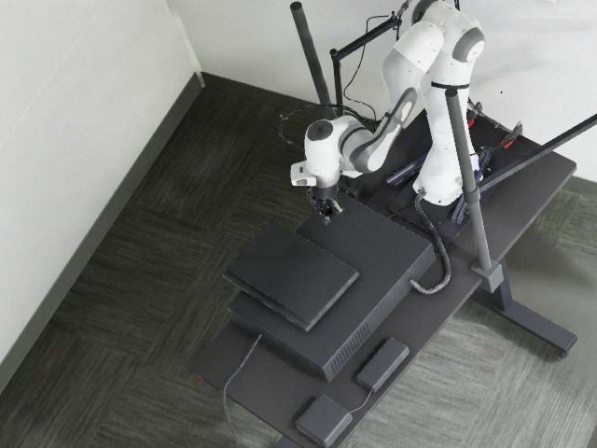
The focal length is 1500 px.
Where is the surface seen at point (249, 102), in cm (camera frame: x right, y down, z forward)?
(-19.9, -49.5, 608.7)

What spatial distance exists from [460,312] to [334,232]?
1050mm

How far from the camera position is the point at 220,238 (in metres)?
5.722

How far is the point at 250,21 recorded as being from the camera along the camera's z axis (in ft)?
18.471

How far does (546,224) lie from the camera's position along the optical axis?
544.8 centimetres

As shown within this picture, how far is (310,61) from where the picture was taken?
4.123m

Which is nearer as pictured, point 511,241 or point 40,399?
point 511,241

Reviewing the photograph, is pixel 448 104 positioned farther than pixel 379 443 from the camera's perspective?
No

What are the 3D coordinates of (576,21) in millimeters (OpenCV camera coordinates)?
(879, -641, 4721)

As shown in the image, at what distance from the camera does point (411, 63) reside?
3904 millimetres

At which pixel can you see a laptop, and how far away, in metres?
(284,258), 4.370 metres

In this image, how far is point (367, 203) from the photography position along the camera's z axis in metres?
4.552

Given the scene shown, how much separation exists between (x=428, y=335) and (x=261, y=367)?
0.488 metres

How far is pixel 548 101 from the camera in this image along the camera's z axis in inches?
202.24

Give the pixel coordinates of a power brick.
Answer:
(367, 378)

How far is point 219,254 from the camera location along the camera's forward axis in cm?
568.0

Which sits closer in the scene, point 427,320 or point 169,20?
point 427,320

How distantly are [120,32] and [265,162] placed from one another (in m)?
0.780

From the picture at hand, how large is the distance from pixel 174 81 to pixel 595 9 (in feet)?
6.451
